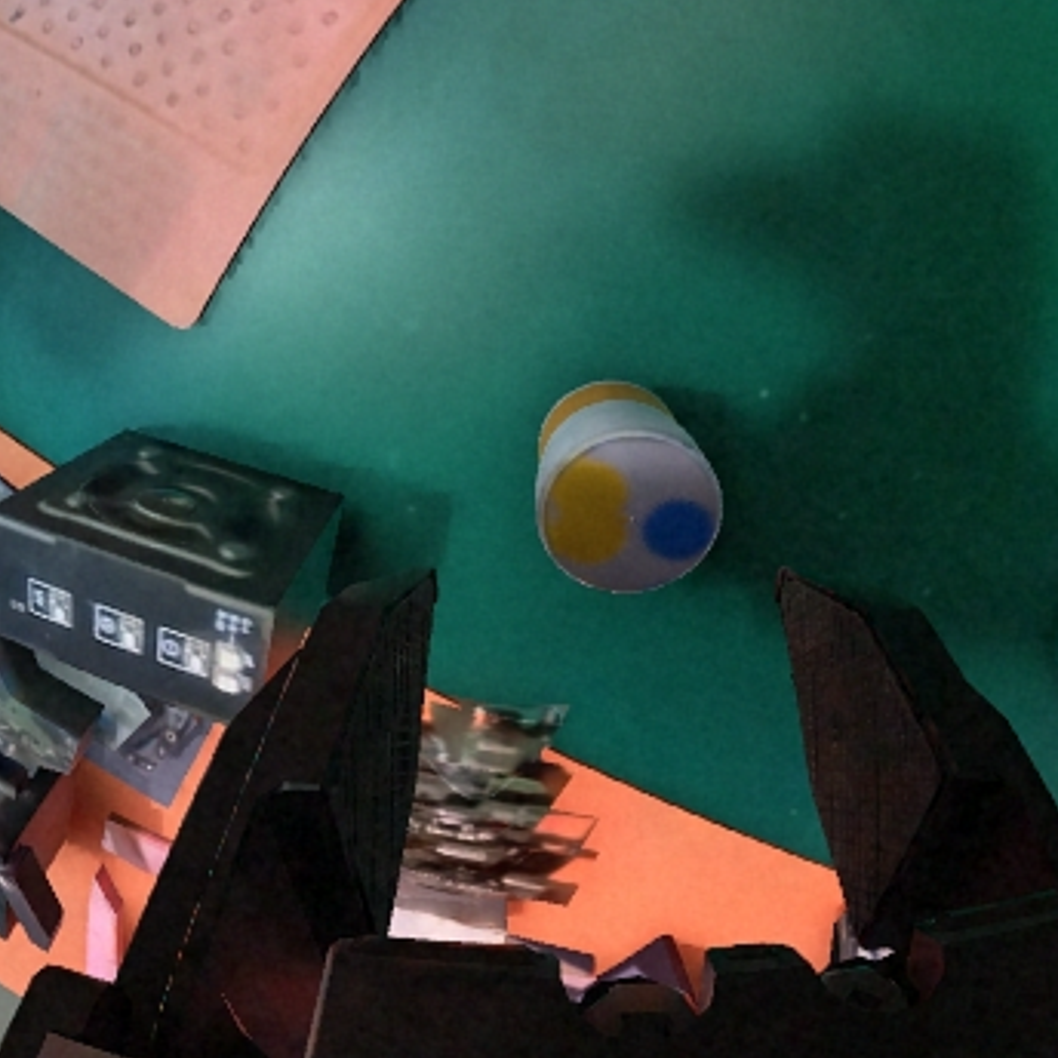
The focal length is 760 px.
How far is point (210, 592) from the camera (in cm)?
11.7
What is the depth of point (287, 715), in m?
0.061
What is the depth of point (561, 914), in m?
0.227
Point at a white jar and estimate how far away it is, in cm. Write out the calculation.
Location: (601, 490)
Endpoints: (535, 487), (719, 487)
Apparent span = 719 - 535 = 184 px
True span: about 3.2 cm
Distance from the camera = focal length * true span / apparent span = 760 * 3.2 / 184 = 13.2 cm
